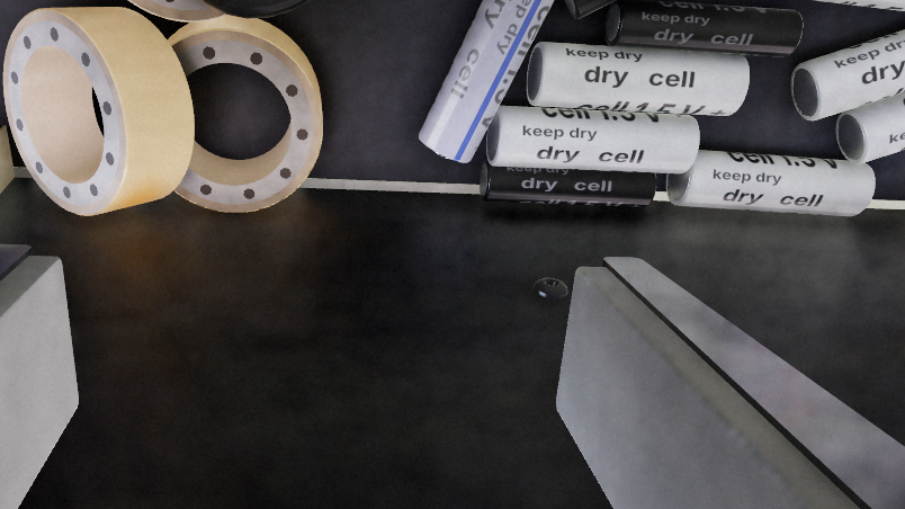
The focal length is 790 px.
### What would it take, sideways and vertically, for the arm to point at the white battery near (464,122)? [centimetres] Roughly is fine.
Right by 3 cm; up by 1 cm.

### What would it take, sideways and vertically, for the arm to point at the spot at pixel (779,338)? [centimetres] Roughly is fine.
Right by 9 cm; down by 3 cm.

### Looking at this frame, how far are the fingertips from the beige tape roll near (274,172)? [centimetres] Roughly is fine.
10 cm.

